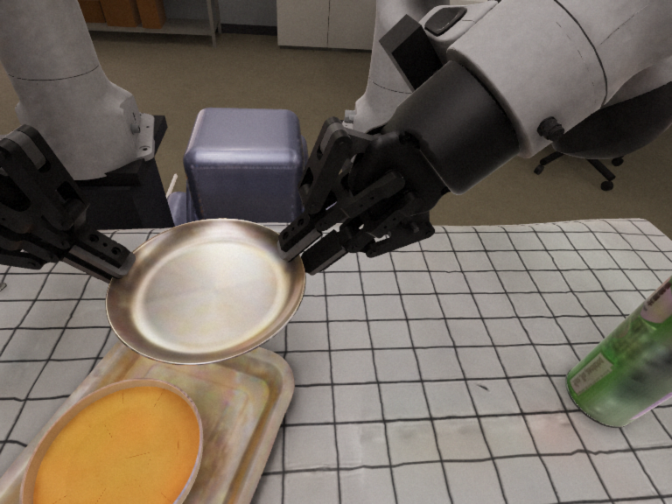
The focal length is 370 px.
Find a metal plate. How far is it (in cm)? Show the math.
Location: (217, 292)
Edge pixels: (106, 311), (305, 272)
Apparent size = sqrt((305 - 106)^2 + (311 - 272)^2) = 203 px
Actual size ≈ 14.0 cm
Depth = focal length * actual size / apparent size = 370 * 14.0 / 203 = 25.5 cm
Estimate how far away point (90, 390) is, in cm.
33.7
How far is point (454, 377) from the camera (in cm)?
39.2
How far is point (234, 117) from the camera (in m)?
0.713
